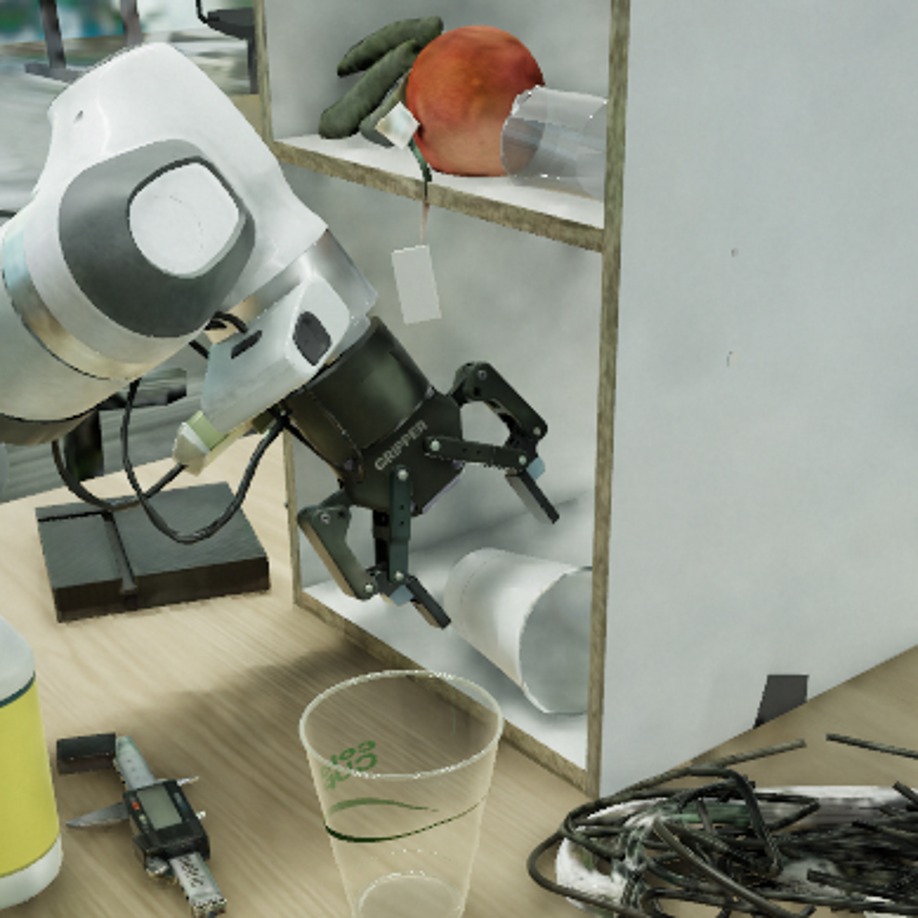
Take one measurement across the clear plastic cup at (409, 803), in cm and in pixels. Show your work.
True span ~ 8.0 cm
Edges: (325, 827), (490, 781)
Apparent span = sqrt((490 - 325)**2 + (827 - 781)**2) = 171 px
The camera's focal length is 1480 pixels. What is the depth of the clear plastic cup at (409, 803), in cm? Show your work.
Depth = focal length * true span / apparent span = 1480 * 8.0 / 171 = 69.2 cm
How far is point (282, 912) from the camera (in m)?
0.736
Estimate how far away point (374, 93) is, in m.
0.848
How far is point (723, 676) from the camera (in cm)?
85.1
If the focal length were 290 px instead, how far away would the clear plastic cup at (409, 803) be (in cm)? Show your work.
Depth = focal length * true span / apparent span = 290 * 8.0 / 171 = 13.6 cm
